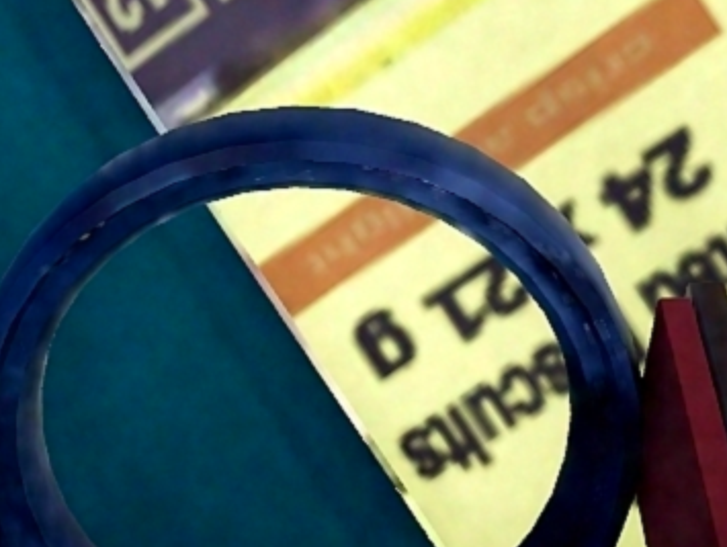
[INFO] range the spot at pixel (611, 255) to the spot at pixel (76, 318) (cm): 9.7
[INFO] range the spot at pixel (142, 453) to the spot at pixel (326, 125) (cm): 13.0
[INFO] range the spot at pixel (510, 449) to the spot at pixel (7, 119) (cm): 10.4
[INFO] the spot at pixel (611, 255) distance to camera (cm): 20.2
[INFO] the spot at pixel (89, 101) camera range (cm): 24.0
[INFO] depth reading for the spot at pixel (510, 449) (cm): 20.9
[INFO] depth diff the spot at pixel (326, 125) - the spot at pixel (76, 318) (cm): -11.6
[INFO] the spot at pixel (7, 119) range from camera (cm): 24.3
